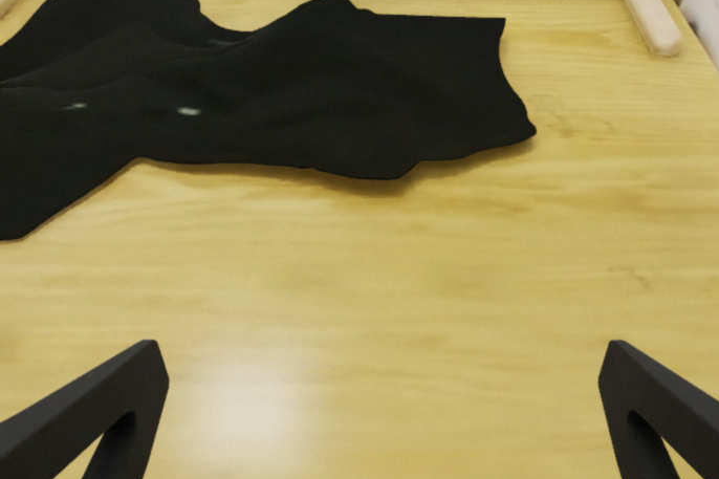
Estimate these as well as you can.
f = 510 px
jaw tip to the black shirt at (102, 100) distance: 31.5cm
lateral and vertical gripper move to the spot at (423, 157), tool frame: Right 2.0cm, down 4.5cm
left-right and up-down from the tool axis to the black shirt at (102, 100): Left 19.1cm, down 1.7cm
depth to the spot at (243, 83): 35.9cm
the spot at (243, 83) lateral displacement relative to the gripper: Left 10.5cm
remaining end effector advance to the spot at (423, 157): 21.9cm
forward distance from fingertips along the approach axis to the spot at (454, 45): 33.6cm
